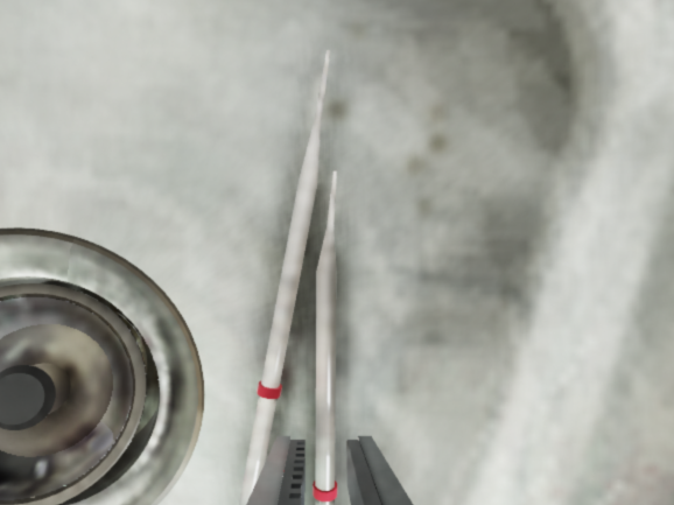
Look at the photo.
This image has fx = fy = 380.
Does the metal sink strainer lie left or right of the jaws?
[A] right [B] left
[B]
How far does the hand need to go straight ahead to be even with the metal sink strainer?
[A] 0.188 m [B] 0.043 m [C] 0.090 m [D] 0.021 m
[D]
